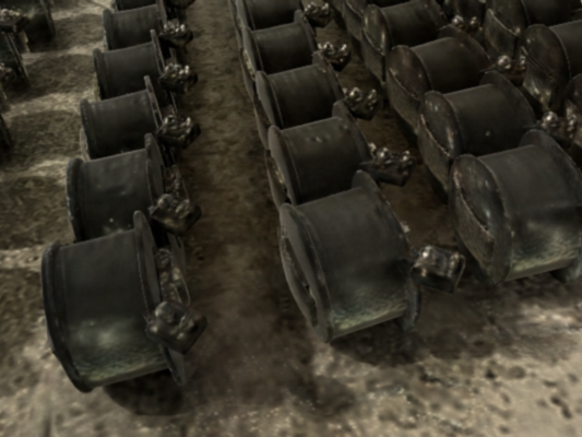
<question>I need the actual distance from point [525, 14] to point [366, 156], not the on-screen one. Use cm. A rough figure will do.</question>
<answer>10 centimetres</answer>
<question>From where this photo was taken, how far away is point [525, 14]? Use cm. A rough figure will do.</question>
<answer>21 centimetres</answer>
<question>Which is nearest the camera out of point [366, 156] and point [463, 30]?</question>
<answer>Point [366, 156]</answer>
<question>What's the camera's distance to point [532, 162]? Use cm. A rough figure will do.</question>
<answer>14 centimetres</answer>
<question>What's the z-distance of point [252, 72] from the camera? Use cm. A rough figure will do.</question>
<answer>20 centimetres</answer>
